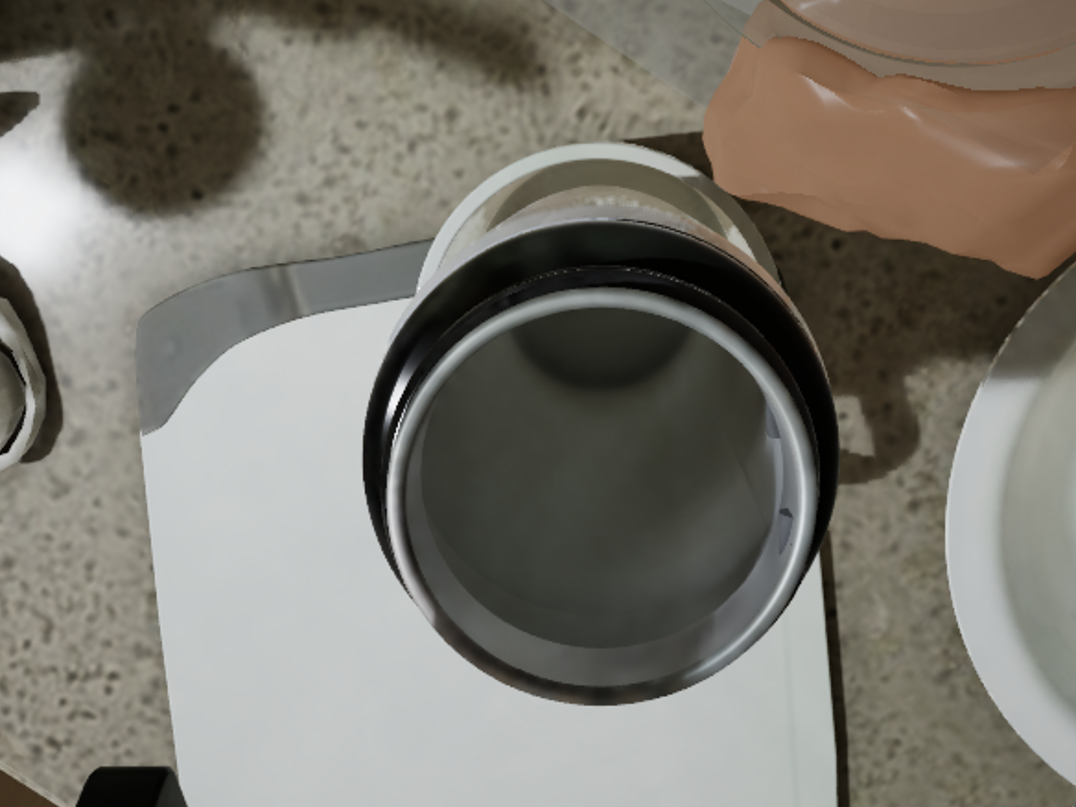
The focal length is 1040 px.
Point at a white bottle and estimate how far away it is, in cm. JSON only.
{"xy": [621, 422], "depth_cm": 29.1}
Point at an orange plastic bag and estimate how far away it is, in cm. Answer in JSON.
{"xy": [1006, 194], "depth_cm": 27.1}
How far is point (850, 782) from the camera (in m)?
0.392
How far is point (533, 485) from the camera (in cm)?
22.4
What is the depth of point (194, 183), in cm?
36.2
